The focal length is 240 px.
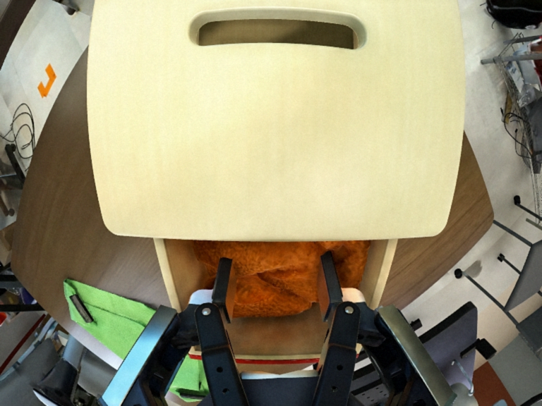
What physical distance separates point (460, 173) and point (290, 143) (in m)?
0.218

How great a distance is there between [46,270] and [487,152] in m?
1.637

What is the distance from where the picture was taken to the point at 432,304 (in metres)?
1.209

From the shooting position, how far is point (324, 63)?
65 mm

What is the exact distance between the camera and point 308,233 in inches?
3.32

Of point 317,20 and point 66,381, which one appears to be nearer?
point 317,20

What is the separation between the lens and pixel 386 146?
7.4 cm

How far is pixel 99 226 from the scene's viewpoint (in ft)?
0.672

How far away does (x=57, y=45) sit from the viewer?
2.139ft

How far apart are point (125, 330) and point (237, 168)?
0.320 metres

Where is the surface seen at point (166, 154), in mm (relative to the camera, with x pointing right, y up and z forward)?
(-35, 16, 74)

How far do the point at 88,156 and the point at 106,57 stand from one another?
16.7 cm

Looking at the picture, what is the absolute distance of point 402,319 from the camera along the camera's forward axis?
87mm

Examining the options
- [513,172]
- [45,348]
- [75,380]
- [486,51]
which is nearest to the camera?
[75,380]

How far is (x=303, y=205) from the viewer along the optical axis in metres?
0.081

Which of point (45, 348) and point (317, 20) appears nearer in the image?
point (317, 20)

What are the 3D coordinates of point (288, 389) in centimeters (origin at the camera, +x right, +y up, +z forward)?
(0.7, -6.8, 6.9)
